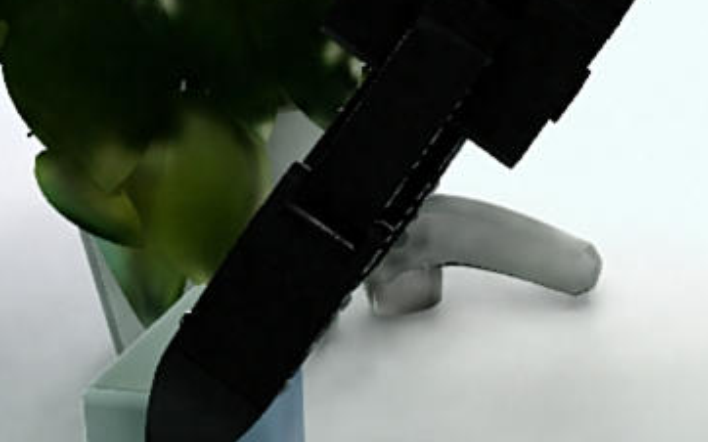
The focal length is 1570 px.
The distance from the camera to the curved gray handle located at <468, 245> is 80 cm.
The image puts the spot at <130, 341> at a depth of 77 cm.
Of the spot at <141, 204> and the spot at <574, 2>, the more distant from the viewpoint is the spot at <141, 204>.
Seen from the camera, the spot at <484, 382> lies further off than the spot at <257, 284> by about 36 cm.
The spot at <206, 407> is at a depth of 36 cm.
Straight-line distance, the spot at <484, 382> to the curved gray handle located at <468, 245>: 11 cm.
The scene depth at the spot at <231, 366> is 36 cm.
